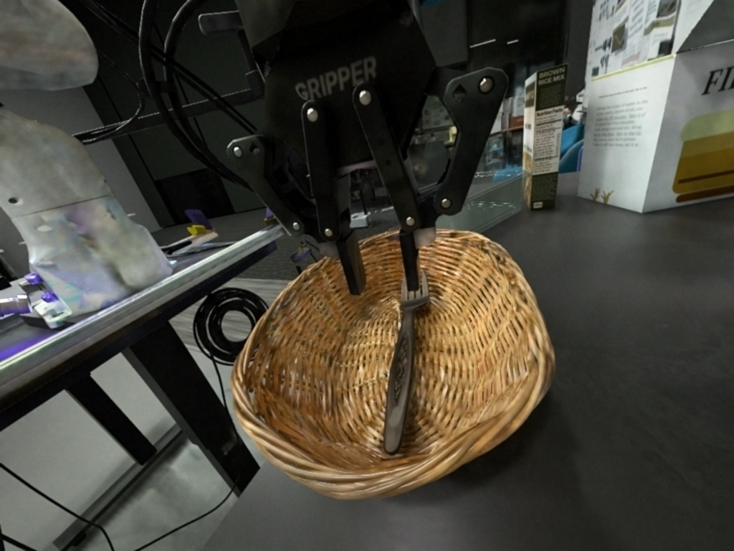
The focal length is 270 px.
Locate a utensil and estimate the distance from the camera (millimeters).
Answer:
(399, 367), 164 millimeters

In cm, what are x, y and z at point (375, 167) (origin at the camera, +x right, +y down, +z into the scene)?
(0.4, -5.4, 13.6)

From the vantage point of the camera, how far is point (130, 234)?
408 millimetres

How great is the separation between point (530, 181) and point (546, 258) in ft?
0.575

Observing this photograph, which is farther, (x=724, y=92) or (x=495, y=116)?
(x=724, y=92)

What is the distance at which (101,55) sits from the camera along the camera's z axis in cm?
43.5

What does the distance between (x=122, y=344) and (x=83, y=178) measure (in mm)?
225

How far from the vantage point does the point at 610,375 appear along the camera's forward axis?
0.152m

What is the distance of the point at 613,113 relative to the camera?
339mm

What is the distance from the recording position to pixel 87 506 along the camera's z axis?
105.1 centimetres

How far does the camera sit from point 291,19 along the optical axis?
0.311ft

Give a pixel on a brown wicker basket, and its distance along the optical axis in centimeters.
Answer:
(337, 454), 10.9 centimeters

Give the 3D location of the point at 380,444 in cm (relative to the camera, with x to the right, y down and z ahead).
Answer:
(0.7, 8.6, 13.9)

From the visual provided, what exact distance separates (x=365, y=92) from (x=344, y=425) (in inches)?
6.48

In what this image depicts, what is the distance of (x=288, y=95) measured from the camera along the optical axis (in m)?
0.128

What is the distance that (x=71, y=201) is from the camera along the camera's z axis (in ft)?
1.143

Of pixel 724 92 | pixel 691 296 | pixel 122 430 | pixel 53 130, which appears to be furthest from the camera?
pixel 122 430
